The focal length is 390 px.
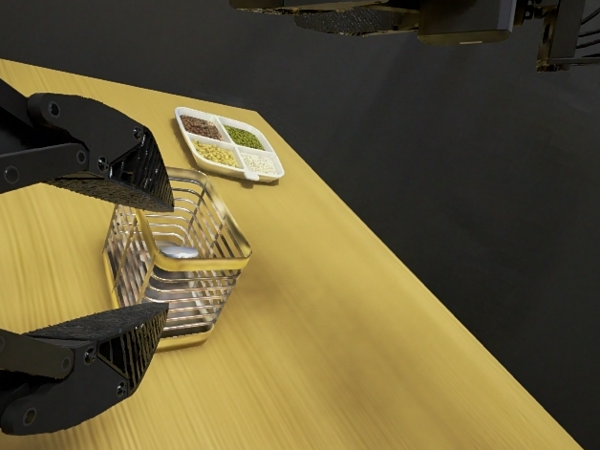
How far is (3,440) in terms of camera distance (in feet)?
0.73

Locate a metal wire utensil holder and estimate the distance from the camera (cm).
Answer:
(142,288), 26.2 cm

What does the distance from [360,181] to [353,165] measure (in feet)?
0.17

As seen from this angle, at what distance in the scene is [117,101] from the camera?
0.60m

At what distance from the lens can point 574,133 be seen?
0.94 m

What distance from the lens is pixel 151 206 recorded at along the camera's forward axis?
179 mm

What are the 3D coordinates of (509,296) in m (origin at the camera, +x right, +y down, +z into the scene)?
(0.576, 0.197, 1.078)

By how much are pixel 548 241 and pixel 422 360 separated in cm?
74.4

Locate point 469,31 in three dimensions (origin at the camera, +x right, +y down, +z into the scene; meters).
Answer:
(0.086, -0.099, 0.200)

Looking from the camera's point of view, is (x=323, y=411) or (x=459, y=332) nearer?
(x=323, y=411)

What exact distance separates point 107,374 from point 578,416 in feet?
4.24

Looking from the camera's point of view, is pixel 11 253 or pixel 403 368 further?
pixel 403 368

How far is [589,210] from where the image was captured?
940 millimetres

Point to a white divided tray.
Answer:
(223,155)

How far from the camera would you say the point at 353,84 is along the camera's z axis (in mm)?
1135

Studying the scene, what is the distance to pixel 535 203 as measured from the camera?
3.299 ft

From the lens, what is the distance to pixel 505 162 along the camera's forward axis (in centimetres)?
103.1

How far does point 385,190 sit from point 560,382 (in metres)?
0.70

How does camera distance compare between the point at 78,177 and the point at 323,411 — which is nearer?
the point at 78,177

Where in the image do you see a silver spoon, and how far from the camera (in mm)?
(179, 249), 202 mm
